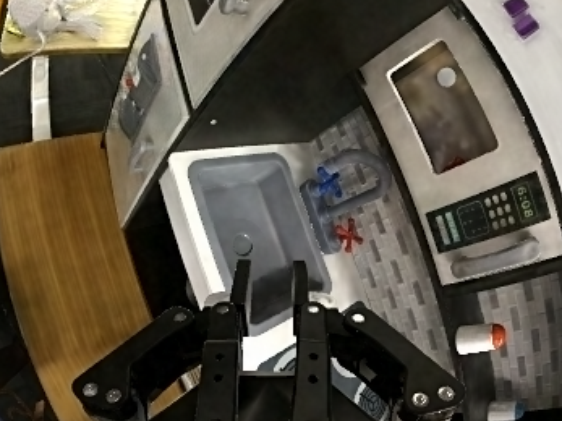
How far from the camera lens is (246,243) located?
504 millimetres

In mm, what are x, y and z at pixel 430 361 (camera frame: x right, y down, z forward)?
(52, 53, 89)

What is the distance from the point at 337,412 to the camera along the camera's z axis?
0.254ft

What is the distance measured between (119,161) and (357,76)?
557 mm

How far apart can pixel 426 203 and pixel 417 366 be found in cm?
25.6

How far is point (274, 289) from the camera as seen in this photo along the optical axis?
0.508m

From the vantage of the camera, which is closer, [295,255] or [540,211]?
[540,211]

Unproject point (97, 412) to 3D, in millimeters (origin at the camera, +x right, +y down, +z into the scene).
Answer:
(-59, 65, 71)

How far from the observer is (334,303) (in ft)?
0.431

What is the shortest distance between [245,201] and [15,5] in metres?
0.652

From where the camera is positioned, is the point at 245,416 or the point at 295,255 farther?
the point at 295,255

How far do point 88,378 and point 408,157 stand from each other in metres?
0.335

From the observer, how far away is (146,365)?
0.309 ft

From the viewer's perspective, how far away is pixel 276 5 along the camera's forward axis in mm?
215

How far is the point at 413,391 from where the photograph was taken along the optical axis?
79mm

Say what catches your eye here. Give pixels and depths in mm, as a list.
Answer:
- microwave door [439, 136]: 292 mm
- white shaker [493, 339]: 262 mm
- faucet [371, 159]: 376 mm

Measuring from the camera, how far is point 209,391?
0.253 feet

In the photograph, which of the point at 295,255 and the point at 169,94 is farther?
the point at 295,255
